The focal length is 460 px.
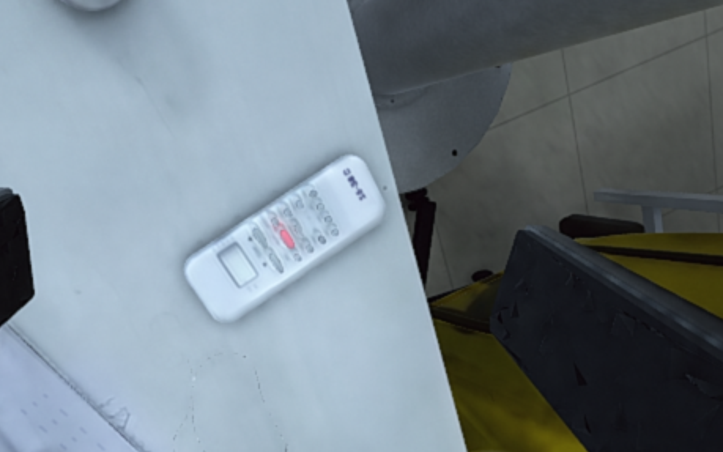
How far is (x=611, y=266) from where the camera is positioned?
0.257ft

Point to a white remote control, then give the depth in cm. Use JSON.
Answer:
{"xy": [230, 271], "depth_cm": 27.8}

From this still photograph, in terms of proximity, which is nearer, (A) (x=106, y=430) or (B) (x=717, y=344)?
(B) (x=717, y=344)

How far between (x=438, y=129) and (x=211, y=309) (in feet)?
2.318

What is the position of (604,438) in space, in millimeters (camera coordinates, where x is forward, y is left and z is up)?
(67, -31, -29)

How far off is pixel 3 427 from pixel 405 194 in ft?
3.378

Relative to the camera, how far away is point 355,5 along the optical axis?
2.619 feet

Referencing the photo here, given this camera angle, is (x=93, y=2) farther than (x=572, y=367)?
Yes

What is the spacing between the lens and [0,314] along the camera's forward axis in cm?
7.1

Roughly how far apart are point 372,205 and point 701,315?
253 mm

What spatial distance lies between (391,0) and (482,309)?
430mm

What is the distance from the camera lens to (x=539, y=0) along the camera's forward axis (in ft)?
1.520

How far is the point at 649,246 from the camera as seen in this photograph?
0.716m

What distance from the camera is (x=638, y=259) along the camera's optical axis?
2.231 ft

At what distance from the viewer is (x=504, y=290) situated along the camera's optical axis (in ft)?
0.319

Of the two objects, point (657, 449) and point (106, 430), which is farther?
point (106, 430)

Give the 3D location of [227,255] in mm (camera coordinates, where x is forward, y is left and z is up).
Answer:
(276, 86, -20)

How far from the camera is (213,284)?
275 mm
